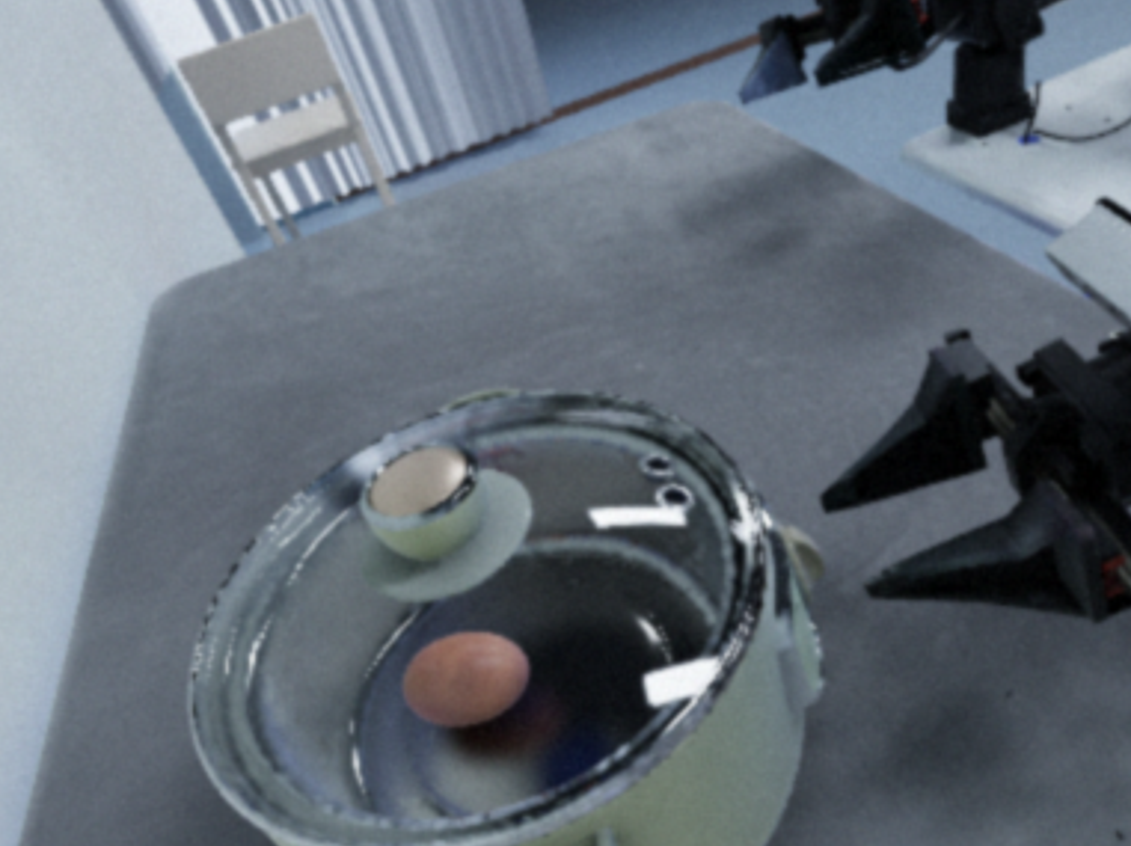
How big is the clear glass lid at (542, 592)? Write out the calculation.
True size ≈ 22.8 cm
Edges: (202, 762), (747, 490)
Size in pixels = √((747 - 202)² + (762 - 490)²) = 609 px
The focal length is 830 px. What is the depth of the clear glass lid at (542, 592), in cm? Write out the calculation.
Depth = focal length × true size / size in pixels = 830 × 22.8 / 609 = 31.1 cm
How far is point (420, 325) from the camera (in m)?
0.810
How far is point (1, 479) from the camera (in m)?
0.597
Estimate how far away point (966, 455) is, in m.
0.383
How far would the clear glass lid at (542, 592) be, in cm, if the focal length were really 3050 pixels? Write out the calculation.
Depth = focal length × true size / size in pixels = 3050 × 22.8 / 609 = 114.2 cm
